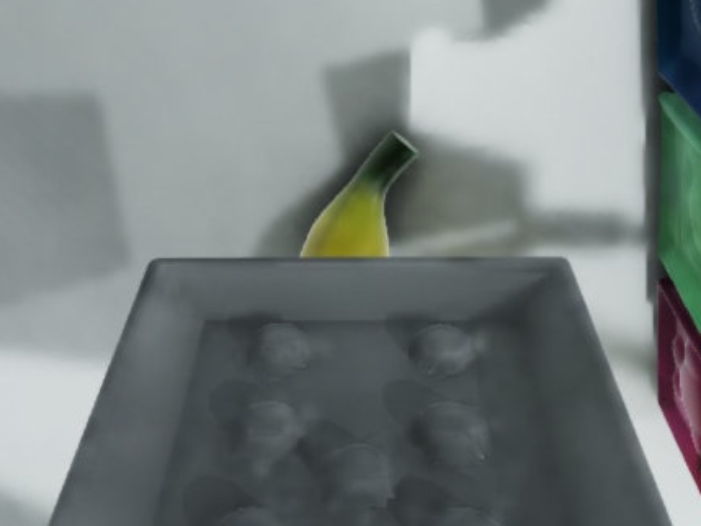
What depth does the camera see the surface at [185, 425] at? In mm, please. The surface at [185, 425] sits about 81 mm away.
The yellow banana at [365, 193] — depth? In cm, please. It's roughly 21.3 cm from the lens.
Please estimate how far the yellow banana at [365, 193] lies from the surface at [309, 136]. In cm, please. About 2.3 cm apart.
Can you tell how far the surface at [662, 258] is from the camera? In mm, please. About 234 mm from the camera.
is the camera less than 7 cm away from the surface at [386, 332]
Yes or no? no
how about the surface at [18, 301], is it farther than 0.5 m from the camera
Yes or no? no
